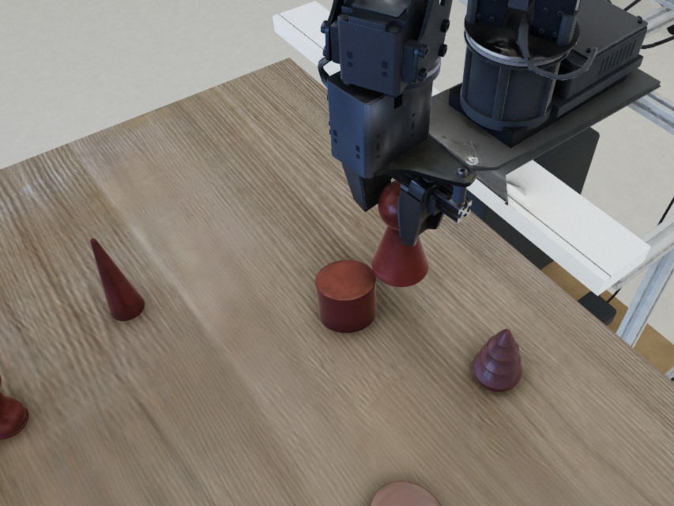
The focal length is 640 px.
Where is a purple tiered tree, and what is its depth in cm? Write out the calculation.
Location: (499, 362)
Edge pixels: (474, 375), (519, 353)
Apparent span = √((519 − 474)² + (375 − 353)²) = 50 px
True span ≈ 3.5 cm
Depth = focal length × true span / apparent span = 640 × 3.5 / 50 = 44.8 cm
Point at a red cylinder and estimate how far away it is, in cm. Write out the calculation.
Location: (355, 308)
Edge pixels: (345, 260), (345, 332)
Apparent span = 332 − 260 = 72 px
True span ≈ 5.2 cm
Depth = focal length × true span / apparent span = 640 × 5.2 / 72 = 46.2 cm
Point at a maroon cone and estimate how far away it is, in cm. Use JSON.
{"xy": [128, 299], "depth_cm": 45.5}
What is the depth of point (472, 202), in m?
0.93
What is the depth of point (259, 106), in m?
0.63
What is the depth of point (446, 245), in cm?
52.1
